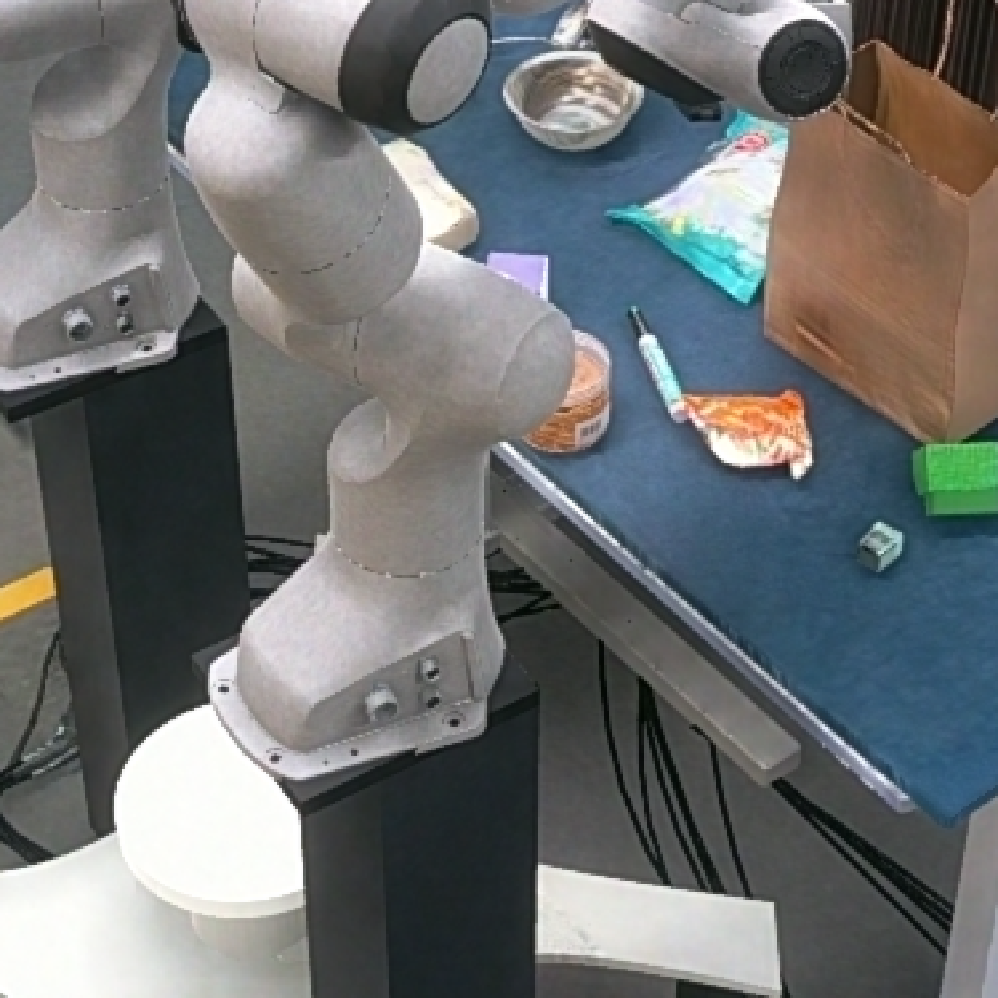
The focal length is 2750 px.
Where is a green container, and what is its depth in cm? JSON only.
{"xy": [959, 483], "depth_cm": 219.9}
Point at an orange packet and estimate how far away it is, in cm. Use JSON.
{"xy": [733, 421], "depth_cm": 225.5}
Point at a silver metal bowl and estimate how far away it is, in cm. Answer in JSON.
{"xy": [597, 113], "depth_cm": 264.3}
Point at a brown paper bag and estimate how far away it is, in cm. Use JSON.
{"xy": [903, 200], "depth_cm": 217.5}
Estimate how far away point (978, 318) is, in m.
2.215
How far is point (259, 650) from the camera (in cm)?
199.8
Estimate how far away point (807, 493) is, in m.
2.241
